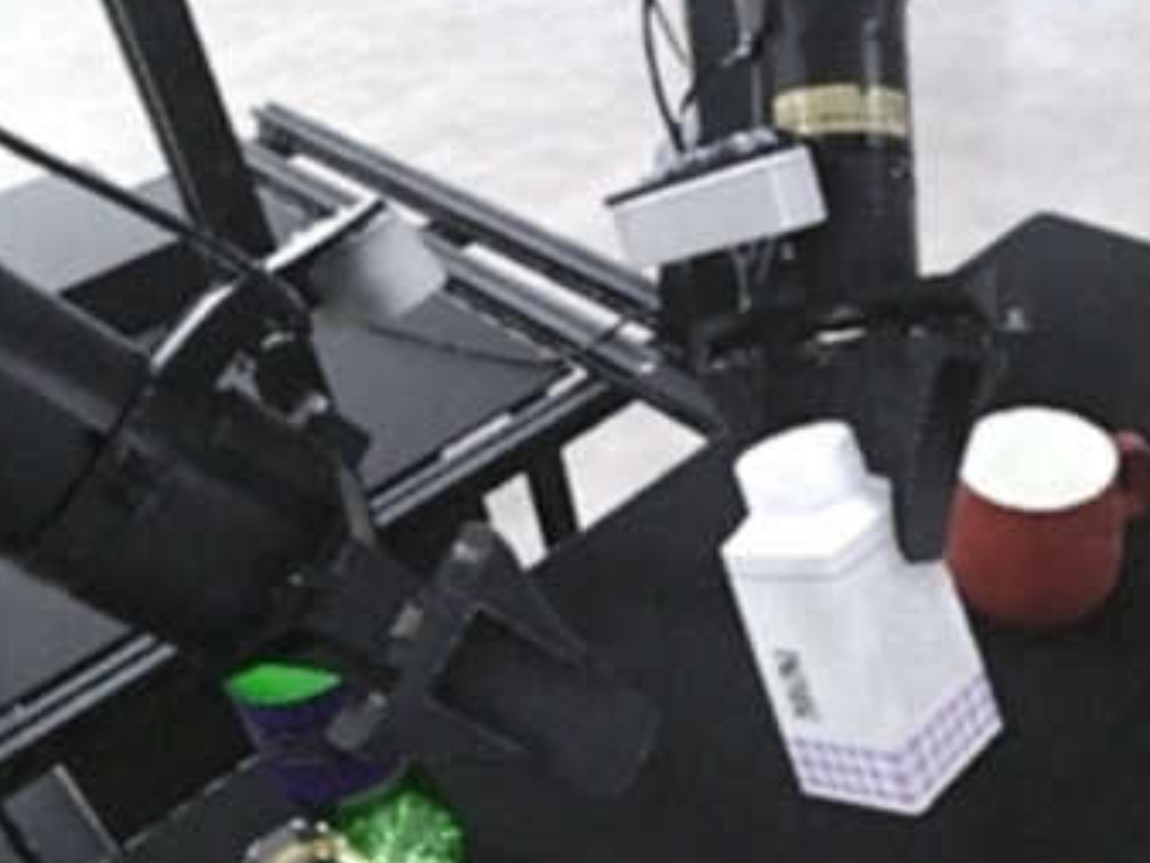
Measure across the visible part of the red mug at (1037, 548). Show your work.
Actual span ~ 11.1 cm
Edge pixels: (1015, 623), (1076, 419)
Span in pixels = sqrt((1076 - 1015)**2 + (623 - 419)**2) = 213 px
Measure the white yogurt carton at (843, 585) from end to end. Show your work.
Actual span ~ 13.4 cm
Edge pixels: (792, 430), (919, 811)
Span in pixels = sqrt((919 - 792)**2 + (811 - 430)**2) = 402 px
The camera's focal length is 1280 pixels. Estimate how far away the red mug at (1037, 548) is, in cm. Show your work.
Distance = focal length * actual span / span in pixels = 1280 * 11.1 / 213 = 66.7 cm
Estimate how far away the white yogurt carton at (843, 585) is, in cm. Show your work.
Distance = focal length * actual span / span in pixels = 1280 * 13.4 / 402 = 42.7 cm
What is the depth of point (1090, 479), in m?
0.688
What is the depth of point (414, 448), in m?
0.970
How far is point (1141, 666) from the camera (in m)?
0.647
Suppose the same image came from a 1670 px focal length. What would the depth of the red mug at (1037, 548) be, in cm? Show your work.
Distance = focal length * actual span / span in pixels = 1670 * 11.1 / 213 = 87.0 cm
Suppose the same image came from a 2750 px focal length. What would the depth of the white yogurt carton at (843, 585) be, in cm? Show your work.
Distance = focal length * actual span / span in pixels = 2750 * 13.4 / 402 = 91.7 cm
